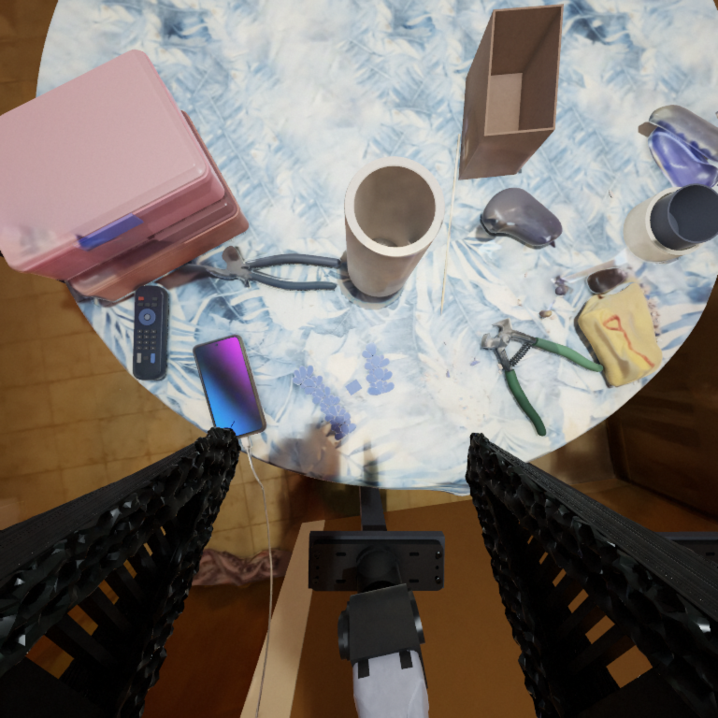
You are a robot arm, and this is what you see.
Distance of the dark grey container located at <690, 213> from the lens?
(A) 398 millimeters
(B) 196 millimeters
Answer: A
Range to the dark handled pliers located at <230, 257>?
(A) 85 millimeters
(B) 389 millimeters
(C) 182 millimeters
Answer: B
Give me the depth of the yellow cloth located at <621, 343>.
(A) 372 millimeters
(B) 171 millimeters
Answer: A
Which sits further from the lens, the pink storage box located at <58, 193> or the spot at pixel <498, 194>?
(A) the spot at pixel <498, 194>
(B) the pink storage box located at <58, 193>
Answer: A
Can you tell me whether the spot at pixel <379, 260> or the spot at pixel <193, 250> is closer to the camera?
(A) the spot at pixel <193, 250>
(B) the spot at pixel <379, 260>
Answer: B
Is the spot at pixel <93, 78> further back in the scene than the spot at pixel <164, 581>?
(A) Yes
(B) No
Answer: A
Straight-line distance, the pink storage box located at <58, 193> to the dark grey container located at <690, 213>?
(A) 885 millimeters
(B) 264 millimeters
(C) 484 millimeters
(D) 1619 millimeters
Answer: A
